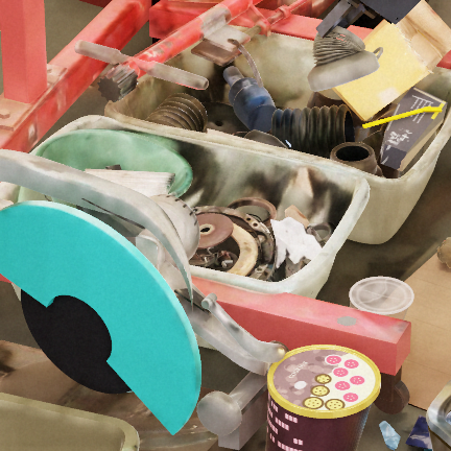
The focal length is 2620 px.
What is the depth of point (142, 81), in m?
4.55
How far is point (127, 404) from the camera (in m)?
3.96
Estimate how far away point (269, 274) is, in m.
4.18
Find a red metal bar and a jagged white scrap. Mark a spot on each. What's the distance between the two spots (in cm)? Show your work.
Red metal bar: pixel (220, 50), depth: about 459.6 cm
Jagged white scrap: pixel (294, 246), depth: about 425.9 cm
Gap in the image plane: about 37.1 cm
Depth gap = 459.6 - 425.9 = 33.7 cm
Distance = sqrt(gap in the image plane^2 + depth gap^2) = sqrt(37.1^2 + 33.7^2) = 50.1 cm
